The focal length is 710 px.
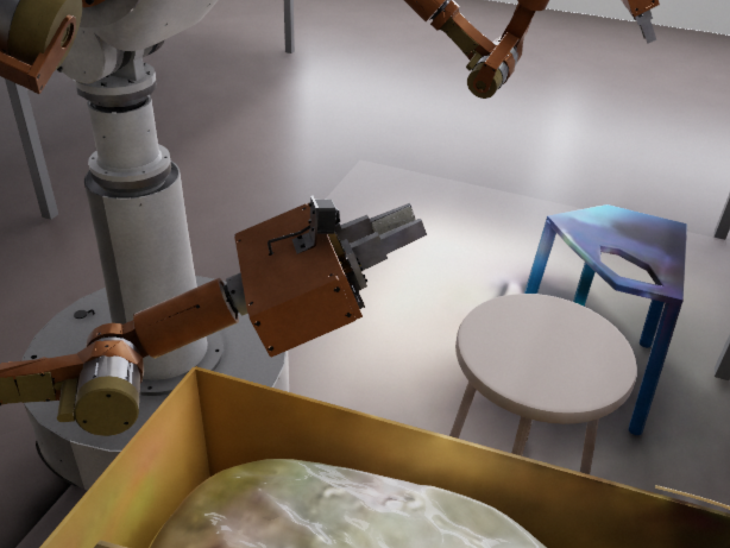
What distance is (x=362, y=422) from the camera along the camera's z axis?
87.9 cm

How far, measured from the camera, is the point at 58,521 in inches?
60.88

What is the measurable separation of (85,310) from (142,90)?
2.166ft

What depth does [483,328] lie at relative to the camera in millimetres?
1436

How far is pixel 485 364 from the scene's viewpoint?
4.437 ft

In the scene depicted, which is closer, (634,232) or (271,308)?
(271,308)

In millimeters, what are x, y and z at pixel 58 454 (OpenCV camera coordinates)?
(-585, 346, 1359)

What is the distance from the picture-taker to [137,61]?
1108 millimetres

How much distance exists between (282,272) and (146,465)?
1.338ft

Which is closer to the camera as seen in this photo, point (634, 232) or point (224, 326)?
point (224, 326)

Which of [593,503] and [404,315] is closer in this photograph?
[593,503]

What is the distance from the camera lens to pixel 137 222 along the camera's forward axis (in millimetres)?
1216

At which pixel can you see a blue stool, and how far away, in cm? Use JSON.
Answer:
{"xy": [658, 257], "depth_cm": 171.4}

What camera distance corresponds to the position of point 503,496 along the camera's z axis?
34.38 inches

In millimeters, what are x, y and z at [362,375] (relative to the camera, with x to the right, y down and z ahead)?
(-8, 276, 1947)

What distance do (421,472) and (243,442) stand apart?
25.4 cm

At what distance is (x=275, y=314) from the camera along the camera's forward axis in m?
0.561

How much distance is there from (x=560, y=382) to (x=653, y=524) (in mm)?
511
